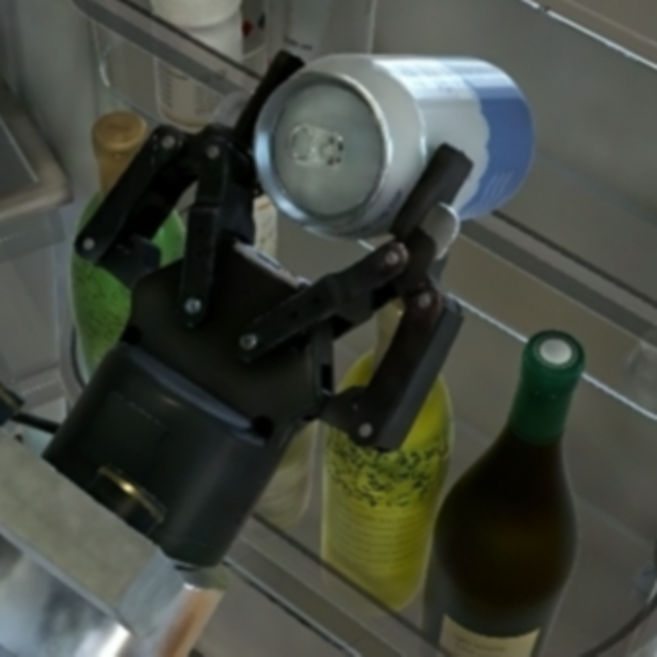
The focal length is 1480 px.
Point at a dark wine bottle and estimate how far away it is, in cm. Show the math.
Position in the image: (494, 517)
Edges: (454, 484), (574, 503)
Span in pixels = √((574 - 454)² + (503 - 484)²) = 121 px
Physical span ≈ 6.2 cm
Depth = focal length · physical span / span in pixels = 1480 · 6.2 / 121 = 75.8 cm
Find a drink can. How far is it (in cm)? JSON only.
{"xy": [373, 162], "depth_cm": 50.4}
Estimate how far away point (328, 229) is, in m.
0.511
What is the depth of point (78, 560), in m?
0.427
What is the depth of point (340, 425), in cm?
50.6
